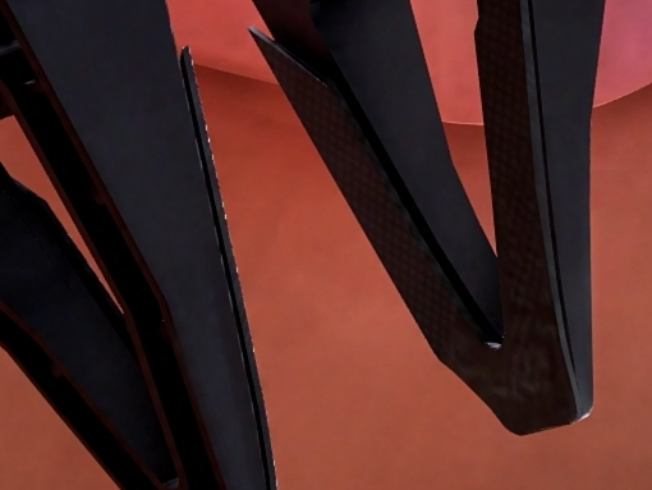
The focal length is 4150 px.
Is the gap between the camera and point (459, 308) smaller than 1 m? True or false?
True
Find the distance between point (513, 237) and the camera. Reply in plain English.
0.478 m from the camera.
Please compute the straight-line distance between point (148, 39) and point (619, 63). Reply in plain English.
Straight line: 0.348 m.
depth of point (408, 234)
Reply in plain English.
Estimated at 0.493 m.
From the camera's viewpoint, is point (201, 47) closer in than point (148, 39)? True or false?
False
